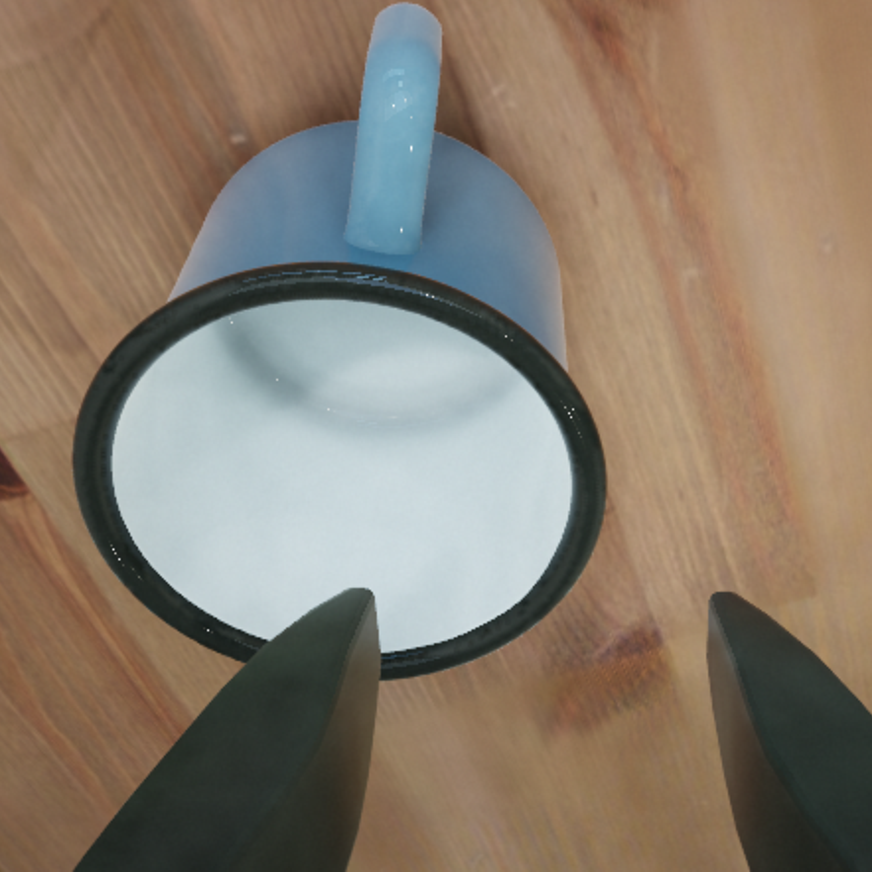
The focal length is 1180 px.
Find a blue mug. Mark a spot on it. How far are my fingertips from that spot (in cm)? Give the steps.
Where the fingertips would meet: pixel (555, 636), depth ≈ 16.5 cm
Blue mug: pixel (407, 342), depth ≈ 27.8 cm
Forward = object depth - fingertip depth = 27.8 - 16.5 = 11.3 cm
Right of the fingertips ≈ -3.6 cm
Down from the fingertips ≈ -4.7 cm
Distance = sqrt(forward^2 + right^2 + down^2) = sqrt(11.3^2 + (-3.6)^2 + (-4.7)^2) = 12.8 cm
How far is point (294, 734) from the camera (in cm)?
13.2
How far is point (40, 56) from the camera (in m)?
0.24
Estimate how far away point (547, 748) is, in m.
0.37
